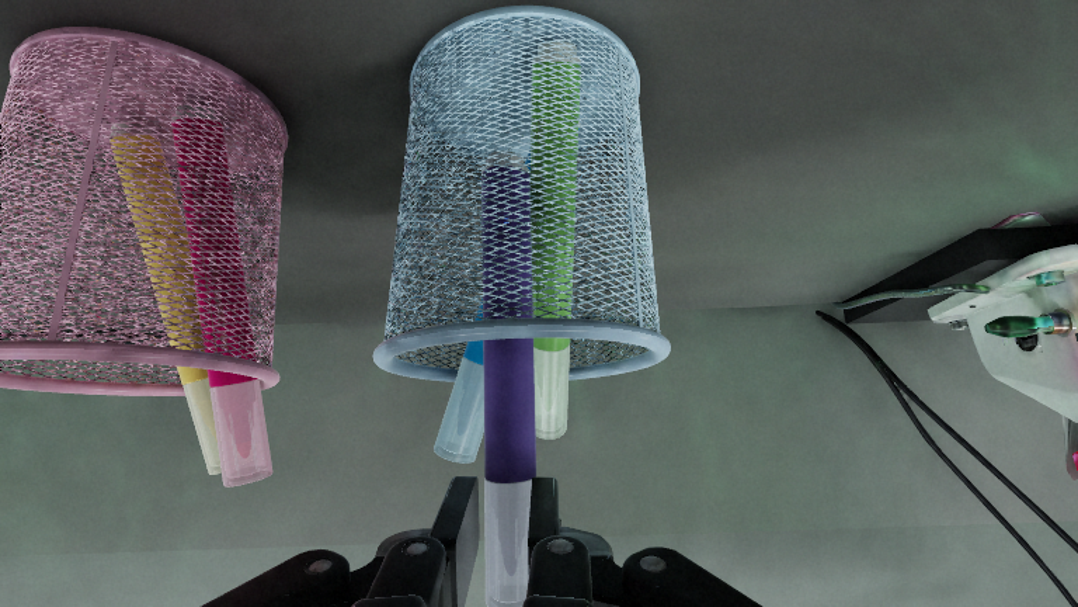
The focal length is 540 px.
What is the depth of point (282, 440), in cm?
50.5
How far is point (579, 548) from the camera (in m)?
0.112
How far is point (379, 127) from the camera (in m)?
0.213
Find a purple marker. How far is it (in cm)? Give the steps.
Location: (504, 363)
Opposite edges: (484, 411), (534, 410)
Size in pixels = sqrt((534 - 484)^2 + (411 - 410)^2) = 50 px
Real size ≈ 1.5 cm
Depth = focal length * real size / size in pixels = 540 * 1.5 / 50 = 16.2 cm
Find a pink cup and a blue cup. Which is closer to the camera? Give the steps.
Pink cup: at (108, 62), depth ≈ 15.8 cm
Blue cup: at (472, 110), depth ≈ 19.9 cm
Comparison: 15.8 < 19.9
Answer: pink cup
